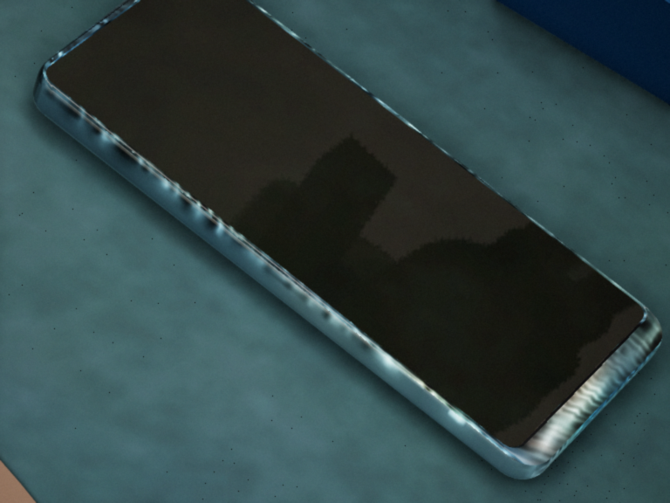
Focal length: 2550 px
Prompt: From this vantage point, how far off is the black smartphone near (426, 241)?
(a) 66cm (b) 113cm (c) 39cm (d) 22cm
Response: a

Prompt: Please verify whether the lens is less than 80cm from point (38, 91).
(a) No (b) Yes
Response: b

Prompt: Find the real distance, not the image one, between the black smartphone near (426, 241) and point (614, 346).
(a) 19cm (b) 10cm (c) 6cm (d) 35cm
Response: c

